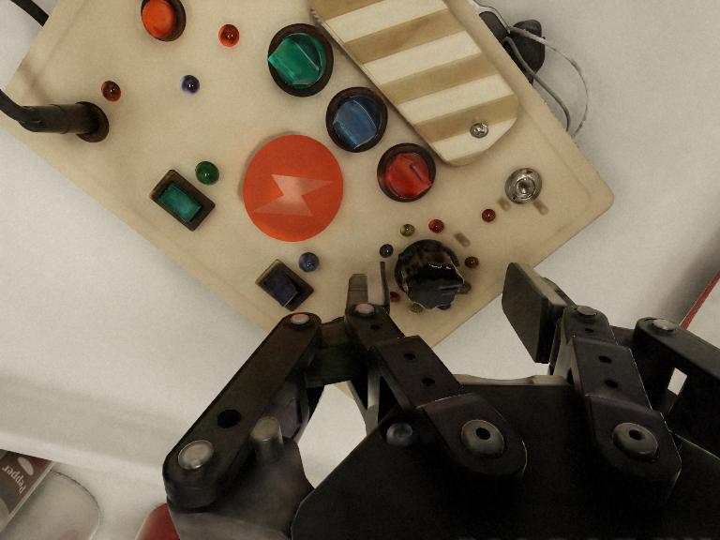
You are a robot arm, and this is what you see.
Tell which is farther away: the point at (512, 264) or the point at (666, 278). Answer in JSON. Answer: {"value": "point at (666, 278)"}
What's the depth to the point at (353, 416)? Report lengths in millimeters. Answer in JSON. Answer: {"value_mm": 254}
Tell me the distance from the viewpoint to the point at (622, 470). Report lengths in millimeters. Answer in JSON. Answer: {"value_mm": 63}
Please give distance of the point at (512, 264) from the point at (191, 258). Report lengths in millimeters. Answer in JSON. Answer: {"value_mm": 131}
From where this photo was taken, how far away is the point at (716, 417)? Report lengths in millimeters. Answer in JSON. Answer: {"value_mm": 96}
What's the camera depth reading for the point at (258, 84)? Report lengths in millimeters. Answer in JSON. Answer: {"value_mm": 149}
